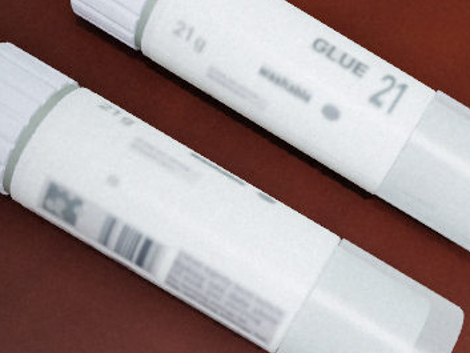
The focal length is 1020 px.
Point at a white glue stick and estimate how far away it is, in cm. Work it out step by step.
Location: (11, 124)
Edge pixels: (95, 249), (163, 133)
Apparent size = sqrt((163 - 95)^2 + (249 - 133)^2) = 134 px
Physical size: about 2.3 cm
Depth = focal length * physical size / apparent size = 1020 * 2.3 / 134 = 17.5 cm
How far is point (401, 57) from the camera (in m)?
0.22
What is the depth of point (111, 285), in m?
0.19
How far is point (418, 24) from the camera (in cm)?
22.9
